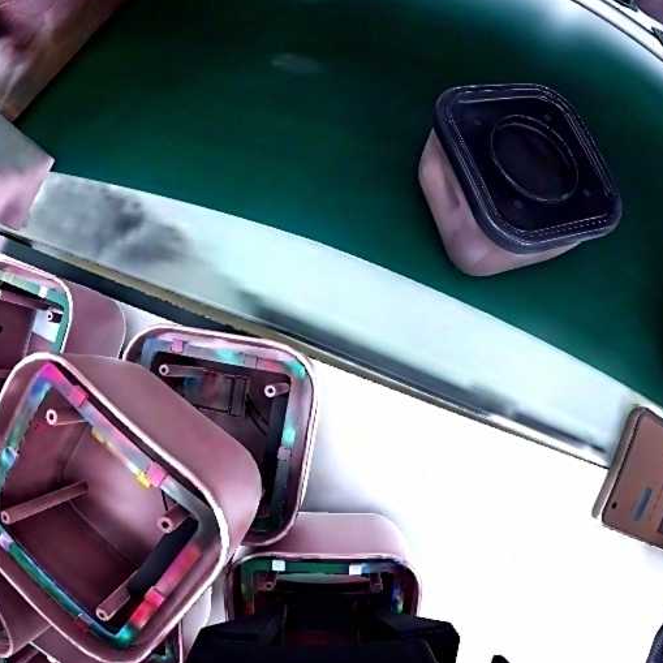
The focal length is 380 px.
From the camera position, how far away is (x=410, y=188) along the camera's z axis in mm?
218

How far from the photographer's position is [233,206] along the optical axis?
215 mm

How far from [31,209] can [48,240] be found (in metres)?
0.038

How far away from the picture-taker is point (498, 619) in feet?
0.585

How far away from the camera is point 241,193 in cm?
21.7

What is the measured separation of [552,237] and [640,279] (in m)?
0.145

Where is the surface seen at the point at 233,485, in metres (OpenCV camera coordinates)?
(-0.026, 0.042, 0.096)

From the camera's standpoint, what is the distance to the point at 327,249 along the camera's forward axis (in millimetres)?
208

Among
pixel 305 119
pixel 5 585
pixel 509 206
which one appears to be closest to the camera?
pixel 5 585

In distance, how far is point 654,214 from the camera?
220 millimetres

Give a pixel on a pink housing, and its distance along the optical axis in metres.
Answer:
(125,559), 0.127 metres

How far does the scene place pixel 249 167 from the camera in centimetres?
21.9

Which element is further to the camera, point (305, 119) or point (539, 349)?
point (305, 119)

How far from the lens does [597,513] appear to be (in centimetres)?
17.9

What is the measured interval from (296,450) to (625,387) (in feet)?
0.706

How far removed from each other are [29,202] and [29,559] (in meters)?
0.245

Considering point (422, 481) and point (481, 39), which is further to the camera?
point (481, 39)

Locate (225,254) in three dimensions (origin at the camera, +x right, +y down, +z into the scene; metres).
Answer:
(-0.059, -0.043, 0.207)
